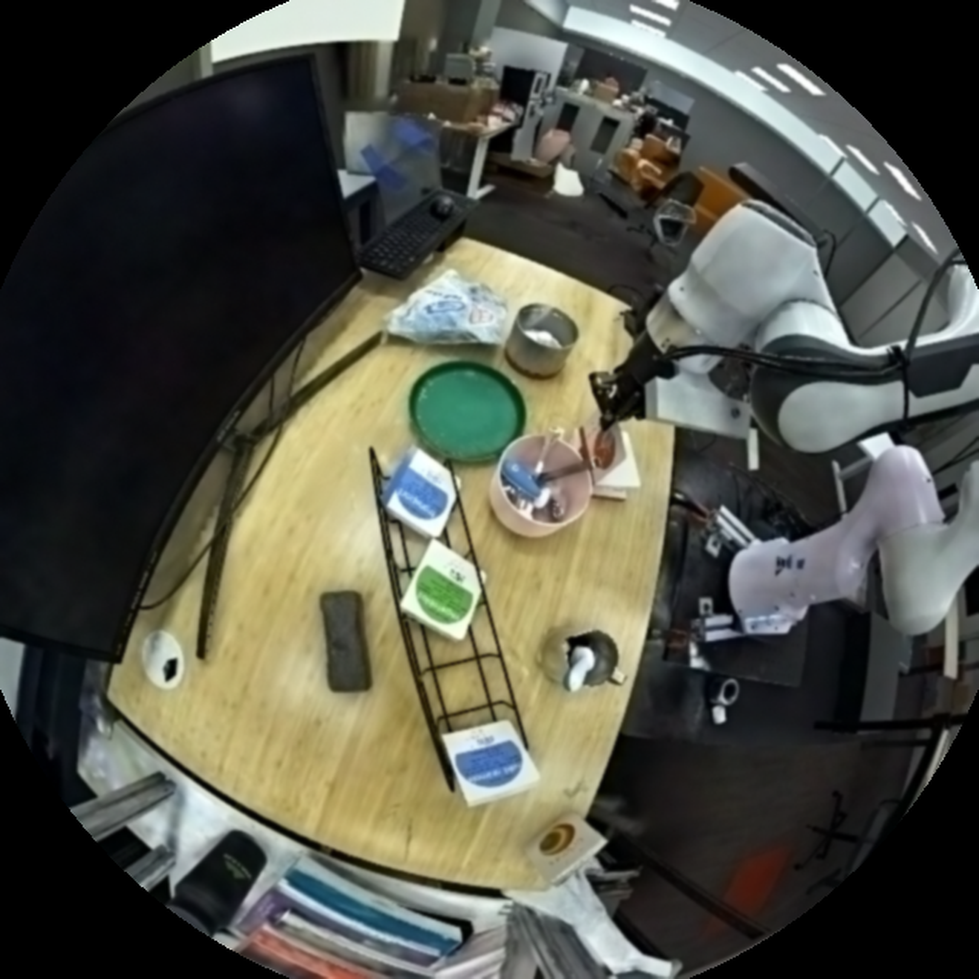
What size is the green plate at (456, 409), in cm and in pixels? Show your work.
True span ≈ 18.7 cm
Opposite edges: (408, 410), (525, 410)
Span in pixels = 525 - 408 = 117 px
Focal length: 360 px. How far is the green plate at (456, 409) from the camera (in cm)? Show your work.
Distance = focal length * true span / span in pixels = 360 * 18.7 / 117 = 57.5 cm
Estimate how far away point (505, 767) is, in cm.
33.4
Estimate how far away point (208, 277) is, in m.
0.280
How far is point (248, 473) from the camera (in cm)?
46.1
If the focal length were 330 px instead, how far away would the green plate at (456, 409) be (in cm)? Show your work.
Distance = focal length * true span / span in pixels = 330 * 18.7 / 117 = 52.7 cm
